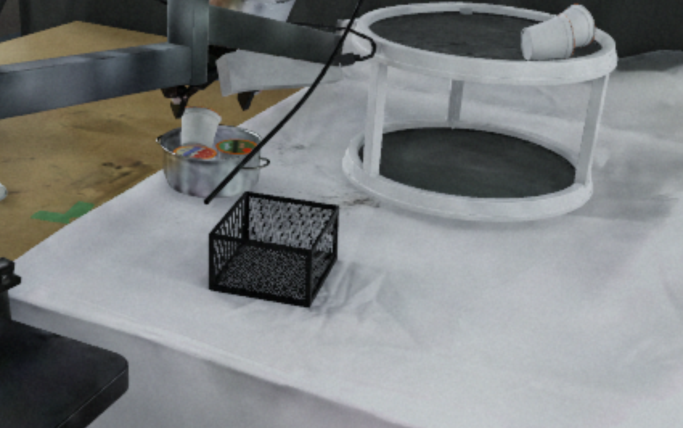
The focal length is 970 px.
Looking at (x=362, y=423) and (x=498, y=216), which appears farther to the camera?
(x=498, y=216)

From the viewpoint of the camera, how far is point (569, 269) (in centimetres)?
100.8

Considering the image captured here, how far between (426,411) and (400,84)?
0.886 meters

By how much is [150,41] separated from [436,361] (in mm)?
1105

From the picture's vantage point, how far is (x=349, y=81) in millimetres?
1585

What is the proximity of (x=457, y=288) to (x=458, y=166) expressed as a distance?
0.965ft

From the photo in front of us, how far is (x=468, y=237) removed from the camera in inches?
41.85

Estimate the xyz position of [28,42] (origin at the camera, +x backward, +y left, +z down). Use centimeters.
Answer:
(-169.0, 55.0, -30.0)

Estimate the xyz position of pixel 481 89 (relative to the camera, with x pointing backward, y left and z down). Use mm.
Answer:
(-1526, -217, -193)

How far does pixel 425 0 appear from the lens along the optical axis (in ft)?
5.178

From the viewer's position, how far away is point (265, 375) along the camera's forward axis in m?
0.790

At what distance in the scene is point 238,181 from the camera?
110.9cm

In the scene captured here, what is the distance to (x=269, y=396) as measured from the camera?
78.2 cm

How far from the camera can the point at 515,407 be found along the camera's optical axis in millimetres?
774

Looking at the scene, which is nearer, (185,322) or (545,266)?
(185,322)

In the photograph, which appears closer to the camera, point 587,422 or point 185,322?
point 587,422

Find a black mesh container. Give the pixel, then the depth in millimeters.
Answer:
(214, 280), 910 millimeters

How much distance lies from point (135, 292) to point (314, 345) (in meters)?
0.184
